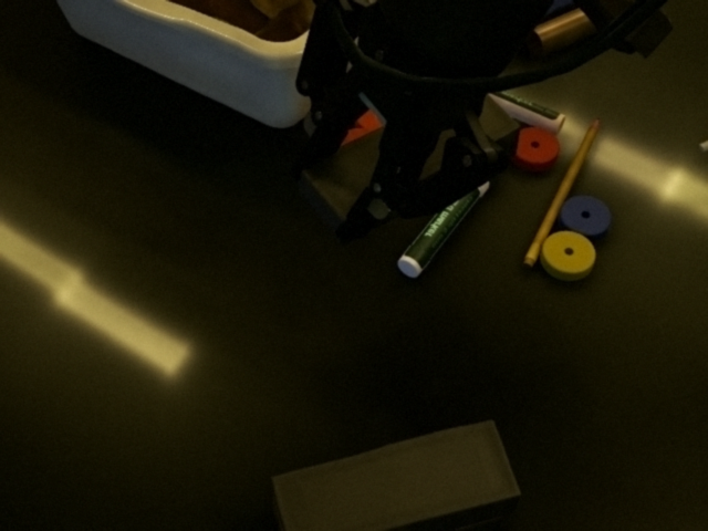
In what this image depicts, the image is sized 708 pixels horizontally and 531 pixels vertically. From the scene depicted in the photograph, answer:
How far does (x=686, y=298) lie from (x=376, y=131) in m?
0.253

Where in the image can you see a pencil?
(547,224)

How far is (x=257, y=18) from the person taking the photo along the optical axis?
0.780 metres

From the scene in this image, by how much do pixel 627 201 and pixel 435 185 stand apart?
27.7 centimetres

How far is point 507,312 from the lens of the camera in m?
0.684

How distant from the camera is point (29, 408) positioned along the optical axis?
25.30 inches

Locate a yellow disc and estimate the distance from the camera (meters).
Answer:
[560,263], 0.694 meters

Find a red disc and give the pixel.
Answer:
(533, 145)

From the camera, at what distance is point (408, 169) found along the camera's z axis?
1.806 feet

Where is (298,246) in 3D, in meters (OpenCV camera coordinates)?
(-0.039, -0.014, 0.716)

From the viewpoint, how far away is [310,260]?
0.709m

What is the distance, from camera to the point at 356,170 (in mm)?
580

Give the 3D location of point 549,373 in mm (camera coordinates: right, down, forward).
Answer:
(126, 70, 657)

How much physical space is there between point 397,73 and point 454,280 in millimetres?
246

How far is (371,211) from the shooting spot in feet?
1.807

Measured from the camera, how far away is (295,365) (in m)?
0.660

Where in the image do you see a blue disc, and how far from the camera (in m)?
(580, 215), 0.718 m

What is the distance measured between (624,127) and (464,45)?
0.344m

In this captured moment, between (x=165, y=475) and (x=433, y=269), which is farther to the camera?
(x=433, y=269)

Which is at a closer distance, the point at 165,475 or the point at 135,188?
the point at 165,475

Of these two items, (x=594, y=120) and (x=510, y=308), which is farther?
(x=594, y=120)
